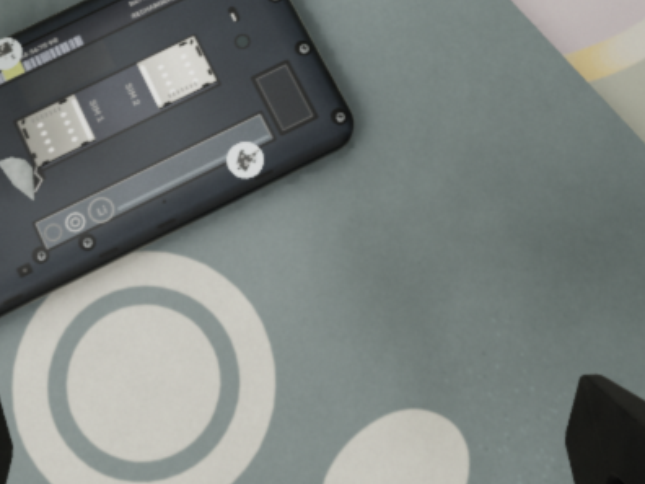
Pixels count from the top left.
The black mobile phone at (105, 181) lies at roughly 20.3 cm from the camera.
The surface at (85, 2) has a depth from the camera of 21.4 cm.
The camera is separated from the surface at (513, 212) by 21.4 cm.
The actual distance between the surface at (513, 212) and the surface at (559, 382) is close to 4.8 cm.
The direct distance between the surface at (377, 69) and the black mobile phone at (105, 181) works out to 8.6 cm.
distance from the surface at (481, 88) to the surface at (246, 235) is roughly 8.1 cm
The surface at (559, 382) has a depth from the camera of 20.6 cm.
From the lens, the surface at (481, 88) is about 22.1 cm away.
